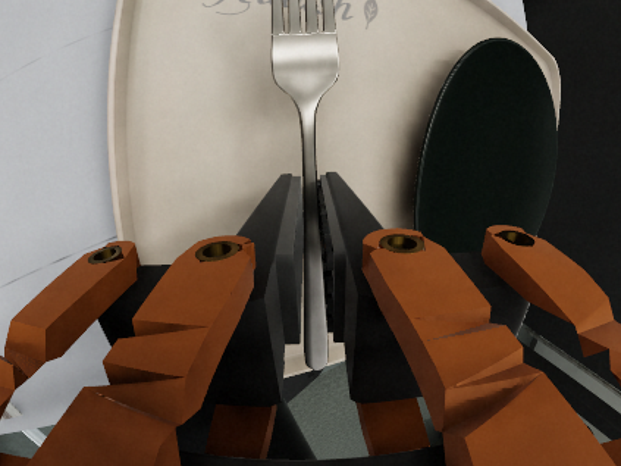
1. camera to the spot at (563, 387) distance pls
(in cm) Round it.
72 cm
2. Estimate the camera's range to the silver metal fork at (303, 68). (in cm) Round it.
9 cm
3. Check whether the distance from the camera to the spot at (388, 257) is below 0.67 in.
no
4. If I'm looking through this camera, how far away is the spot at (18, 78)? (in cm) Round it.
7 cm
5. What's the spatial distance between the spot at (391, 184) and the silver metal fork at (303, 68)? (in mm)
96 mm
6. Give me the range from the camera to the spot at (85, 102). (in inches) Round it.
4 in
